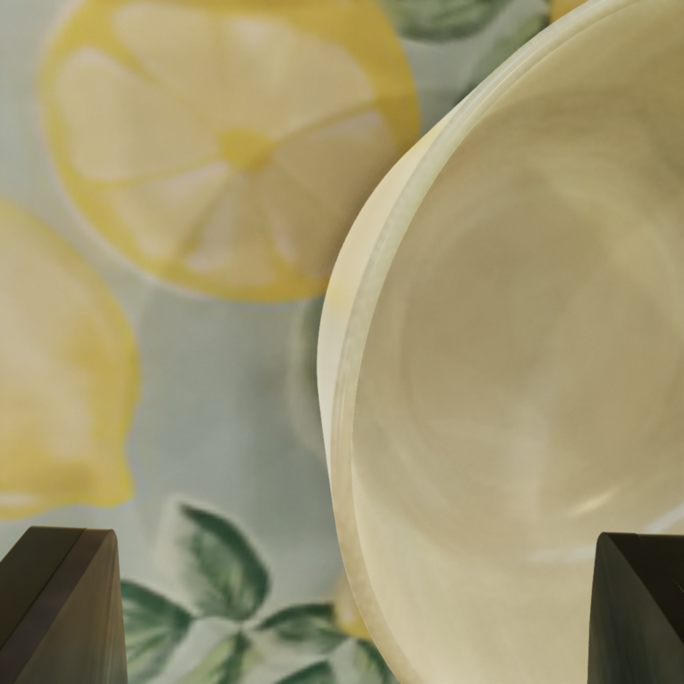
Let me know the depth of the spot at [506, 652]. No need to be exact.
0.17 metres.
Need depth of the spot at [124, 343] from the camera. No need to be exact.
0.17 metres.
Quick one: depth of the spot at [309, 514]? No need to be exact.
0.19 metres.
what is distance between the spot at [506, 652] and the spot at [74, 328]
No need to be exact.
0.11 metres.
distance from camera to the spot at [369, 91]? No need to be exact.
0.17 metres.
Estimate the distance that separates the spot at [309, 514] and the spot at [499, 84]. No need to be exact.
0.12 metres.
Which is closer: the spot at [74, 328], the spot at [499, 84]?
The spot at [499, 84].
